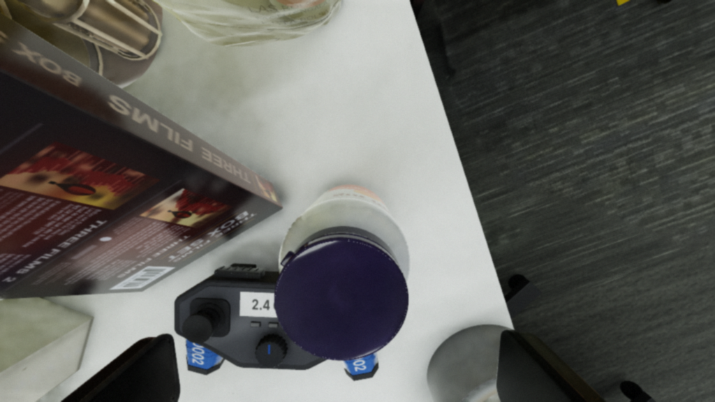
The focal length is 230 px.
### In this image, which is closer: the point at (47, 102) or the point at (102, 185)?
The point at (47, 102).

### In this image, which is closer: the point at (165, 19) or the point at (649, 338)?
The point at (165, 19).

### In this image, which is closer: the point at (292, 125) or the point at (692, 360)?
The point at (292, 125).

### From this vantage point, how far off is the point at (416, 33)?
Approx. 6 in.

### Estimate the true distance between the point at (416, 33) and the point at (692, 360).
Approx. 78 in.

